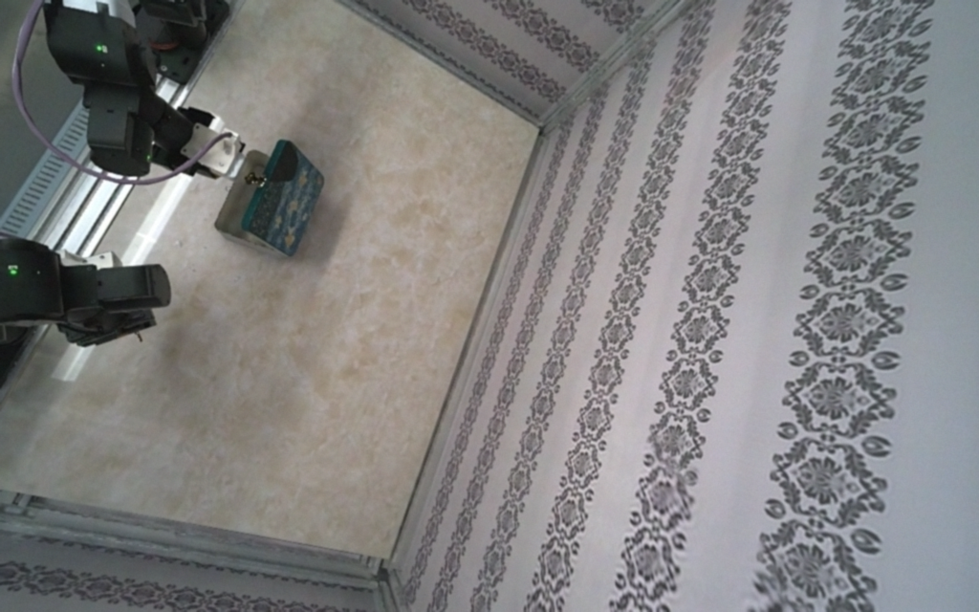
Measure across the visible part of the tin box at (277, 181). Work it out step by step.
Physical size: about 21.5 cm
Edge pixels: (250, 248), (293, 144)
Size in the image = sqrt((293 - 250)^2 + (248 - 144)^2) = 113 px
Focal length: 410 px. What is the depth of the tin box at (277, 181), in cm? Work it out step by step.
Depth = focal length * physical size / size in the image = 410 * 21.5 / 113 = 78.0 cm
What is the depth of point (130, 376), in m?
0.719
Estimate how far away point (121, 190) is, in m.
0.739
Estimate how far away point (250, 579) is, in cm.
77.2
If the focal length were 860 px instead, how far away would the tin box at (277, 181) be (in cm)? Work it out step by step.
Depth = focal length * physical size / size in the image = 860 * 21.5 / 113 = 163.6 cm
